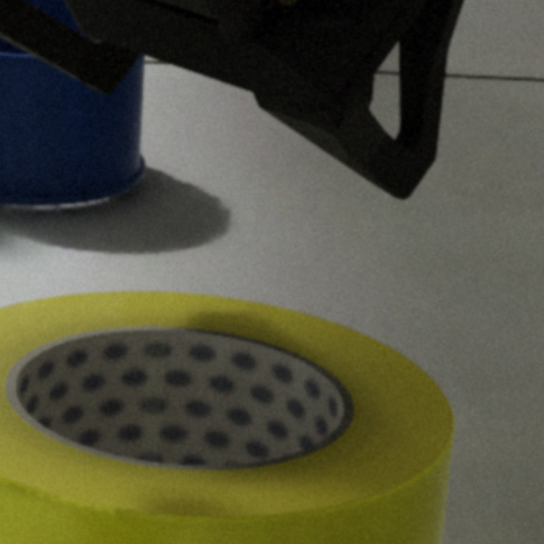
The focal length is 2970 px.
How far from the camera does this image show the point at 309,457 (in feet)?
2.167

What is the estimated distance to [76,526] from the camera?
0.632 m

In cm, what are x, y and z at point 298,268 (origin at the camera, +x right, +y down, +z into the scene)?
(0.8, -0.1, 89.8)

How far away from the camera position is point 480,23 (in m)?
1.159

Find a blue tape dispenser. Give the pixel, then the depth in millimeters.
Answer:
[87, 137], 924 millimeters

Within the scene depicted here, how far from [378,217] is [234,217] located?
1.85 inches

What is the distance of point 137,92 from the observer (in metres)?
0.940

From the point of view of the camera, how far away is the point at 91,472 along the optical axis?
64.4 centimetres

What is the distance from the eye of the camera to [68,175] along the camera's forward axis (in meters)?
0.925

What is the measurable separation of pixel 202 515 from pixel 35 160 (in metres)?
0.309

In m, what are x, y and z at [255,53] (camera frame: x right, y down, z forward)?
(-0.003, -0.046, 0.625)

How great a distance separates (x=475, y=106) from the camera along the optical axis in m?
1.061

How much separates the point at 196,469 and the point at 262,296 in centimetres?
22.8

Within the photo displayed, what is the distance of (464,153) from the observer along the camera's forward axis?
1.011 meters
